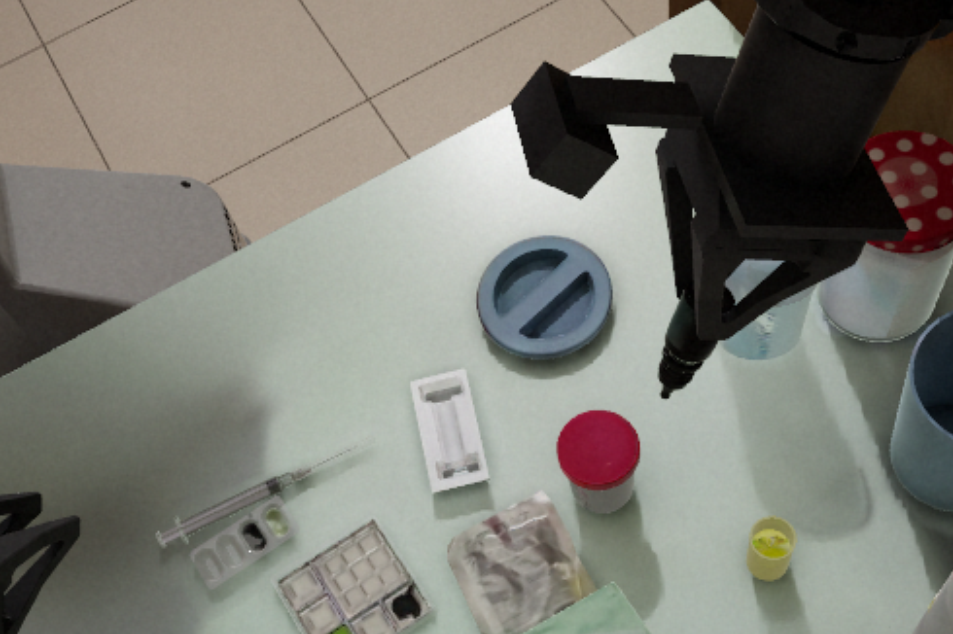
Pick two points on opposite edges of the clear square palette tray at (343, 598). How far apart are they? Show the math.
Real size: about 7.6 cm
Edges: (299, 631), (406, 561)
Size in the image = sqrt((406 - 299)^2 + (631 - 561)^2) = 128 px
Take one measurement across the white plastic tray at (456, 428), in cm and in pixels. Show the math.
Real size: about 3.8 cm
Edges: (420, 436), (478, 424)
Size in the image = sqrt((478 - 420)^2 + (436 - 424)^2) = 59 px
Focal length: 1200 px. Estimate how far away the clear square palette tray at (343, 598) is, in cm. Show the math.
Distance from the camera = focal length * real size / size in the image = 1200 * 7.6 / 128 = 71.2 cm
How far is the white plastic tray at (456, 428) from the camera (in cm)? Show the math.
Distance from the camera = focal length * real size / size in the image = 1200 * 3.8 / 59 = 77.3 cm
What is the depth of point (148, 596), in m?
0.754
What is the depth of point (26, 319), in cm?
123.5
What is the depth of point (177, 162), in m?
1.857
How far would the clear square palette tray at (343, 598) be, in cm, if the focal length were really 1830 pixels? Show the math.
Distance from the camera = focal length * real size / size in the image = 1830 * 7.6 / 128 = 108.7 cm
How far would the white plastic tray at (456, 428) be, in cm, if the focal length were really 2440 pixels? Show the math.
Distance from the camera = focal length * real size / size in the image = 2440 * 3.8 / 59 = 157.2 cm
